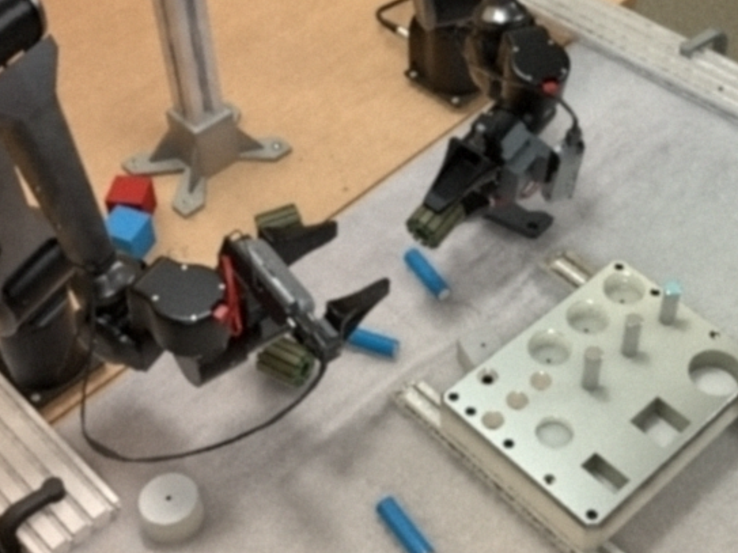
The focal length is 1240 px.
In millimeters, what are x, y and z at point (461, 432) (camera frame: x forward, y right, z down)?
(1088, 81, 136)

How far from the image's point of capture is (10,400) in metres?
1.18

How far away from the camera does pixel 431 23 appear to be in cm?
136.2

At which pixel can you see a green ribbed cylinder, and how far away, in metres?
[428,224], 1.146 metres

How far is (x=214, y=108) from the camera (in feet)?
4.39

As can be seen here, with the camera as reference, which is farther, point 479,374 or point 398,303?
point 398,303

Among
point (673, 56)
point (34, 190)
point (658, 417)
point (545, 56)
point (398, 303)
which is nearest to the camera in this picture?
point (34, 190)

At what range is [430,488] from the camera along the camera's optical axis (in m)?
1.11

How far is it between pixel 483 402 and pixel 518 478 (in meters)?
0.08

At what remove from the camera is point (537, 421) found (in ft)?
3.51

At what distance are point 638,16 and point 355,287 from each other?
0.55 metres

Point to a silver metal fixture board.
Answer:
(657, 396)

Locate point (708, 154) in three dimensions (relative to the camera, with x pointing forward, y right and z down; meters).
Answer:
(1.377, 0.387, -0.139)

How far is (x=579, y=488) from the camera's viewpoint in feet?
3.36

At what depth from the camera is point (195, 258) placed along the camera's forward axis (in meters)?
1.31

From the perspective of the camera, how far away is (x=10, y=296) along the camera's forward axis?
108.3 centimetres

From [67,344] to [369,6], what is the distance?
659 millimetres

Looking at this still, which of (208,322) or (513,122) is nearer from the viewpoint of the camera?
(208,322)

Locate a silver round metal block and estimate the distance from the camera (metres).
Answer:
(159, 512), 1.070 metres

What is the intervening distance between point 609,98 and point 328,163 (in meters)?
0.35
